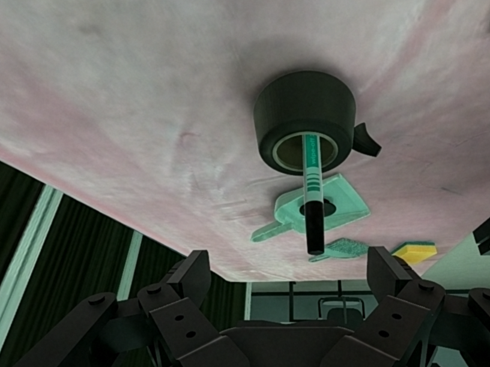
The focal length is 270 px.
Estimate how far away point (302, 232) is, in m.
0.51
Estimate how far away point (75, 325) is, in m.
0.09
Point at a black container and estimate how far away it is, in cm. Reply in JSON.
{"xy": [280, 147], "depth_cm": 30.2}
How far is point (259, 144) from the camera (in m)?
0.25
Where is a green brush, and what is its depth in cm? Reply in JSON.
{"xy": [336, 247], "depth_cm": 65.6}
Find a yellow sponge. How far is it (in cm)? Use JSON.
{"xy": [408, 254], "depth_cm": 63.6}
